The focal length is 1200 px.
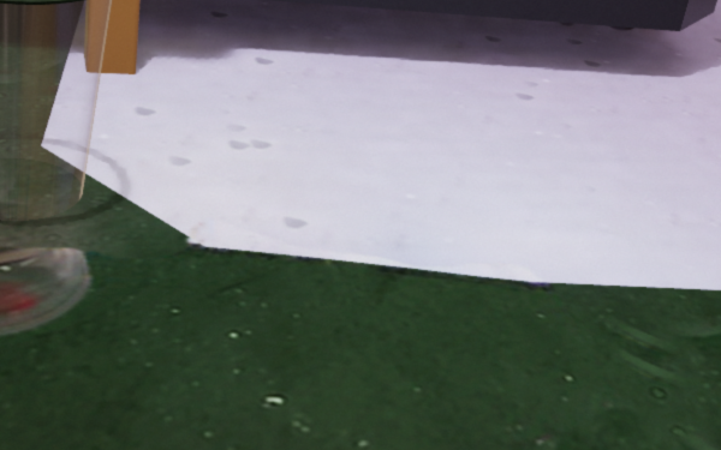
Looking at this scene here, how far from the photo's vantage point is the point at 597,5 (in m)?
0.986

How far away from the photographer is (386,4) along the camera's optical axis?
951 mm

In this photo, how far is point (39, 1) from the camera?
594 mm

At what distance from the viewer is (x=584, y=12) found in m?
0.987

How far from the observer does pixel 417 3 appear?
0.956 meters

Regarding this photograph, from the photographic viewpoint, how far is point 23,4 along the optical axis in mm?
592

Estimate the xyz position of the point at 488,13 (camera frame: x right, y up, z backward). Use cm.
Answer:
(10.3, 17.1, -97.2)

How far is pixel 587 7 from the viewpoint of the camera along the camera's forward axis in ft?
3.233

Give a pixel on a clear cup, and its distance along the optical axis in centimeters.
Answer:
(7, 37), 60.2 centimeters

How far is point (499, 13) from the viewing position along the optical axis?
3.194 ft
